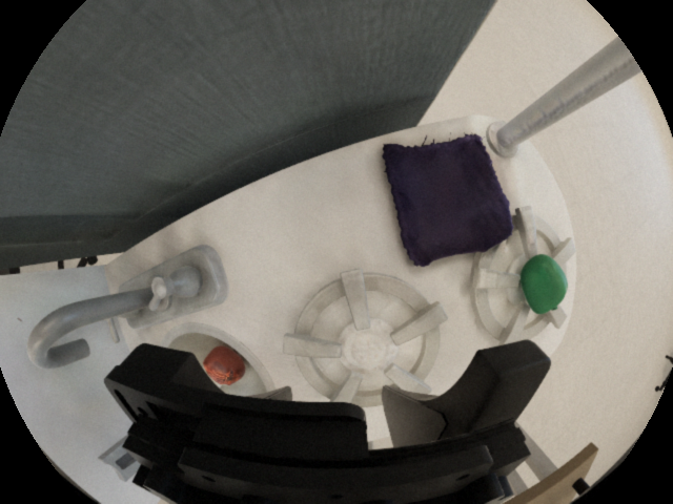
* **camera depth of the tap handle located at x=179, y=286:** 0.171 metres
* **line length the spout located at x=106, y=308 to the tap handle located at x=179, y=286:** 0.068 metres
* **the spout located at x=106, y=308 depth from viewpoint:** 0.126 metres
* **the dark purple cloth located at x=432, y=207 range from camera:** 0.193 metres
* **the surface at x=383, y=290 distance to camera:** 0.196 metres
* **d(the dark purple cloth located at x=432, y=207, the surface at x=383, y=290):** 0.081 metres
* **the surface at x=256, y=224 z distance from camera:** 0.211 metres
